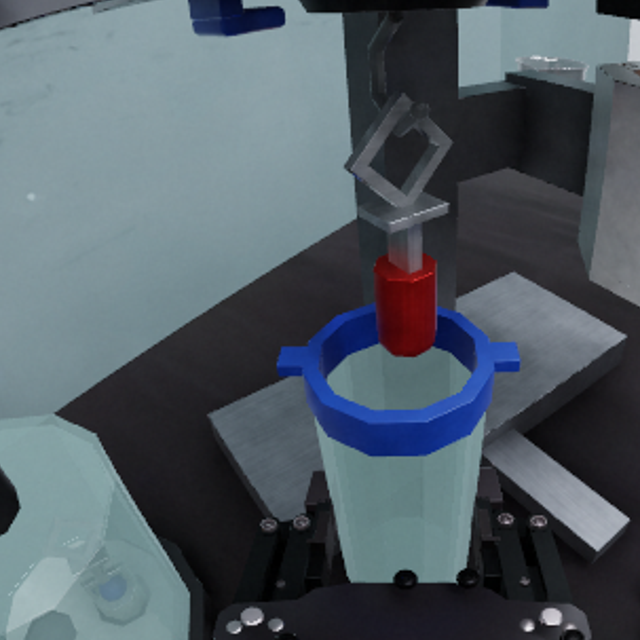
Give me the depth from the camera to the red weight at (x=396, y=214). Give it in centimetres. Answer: 11.1
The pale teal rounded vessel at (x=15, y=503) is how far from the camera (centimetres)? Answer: 15.0
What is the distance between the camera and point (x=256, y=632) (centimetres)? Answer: 11.7
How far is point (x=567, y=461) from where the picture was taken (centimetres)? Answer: 24.8
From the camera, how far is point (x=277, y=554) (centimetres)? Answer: 15.7
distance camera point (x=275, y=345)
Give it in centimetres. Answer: 35.6
